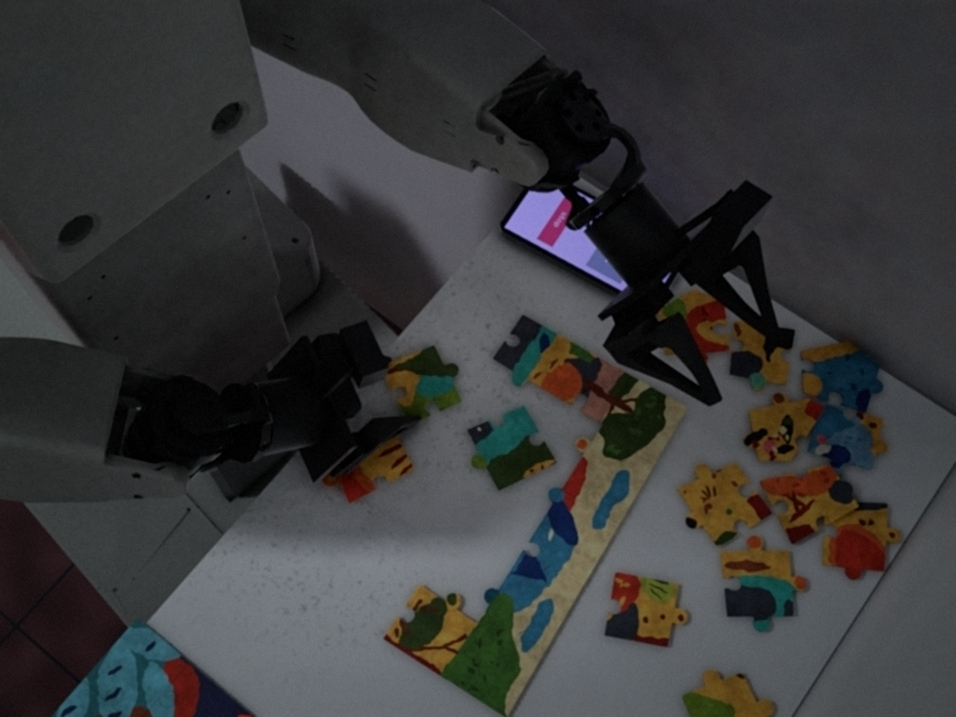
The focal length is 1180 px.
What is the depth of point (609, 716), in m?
0.928
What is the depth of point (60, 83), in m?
0.624
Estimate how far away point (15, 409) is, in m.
0.809
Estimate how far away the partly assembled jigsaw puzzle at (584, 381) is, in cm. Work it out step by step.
Physical span ≈ 7.8 cm
Edge pixels: (550, 362), (627, 406)
Span in pixels = √((627 - 550)² + (406 - 362)²) = 89 px
Depth = focal length · physical span / span in pixels = 1180 · 7.8 / 89 = 103.4 cm
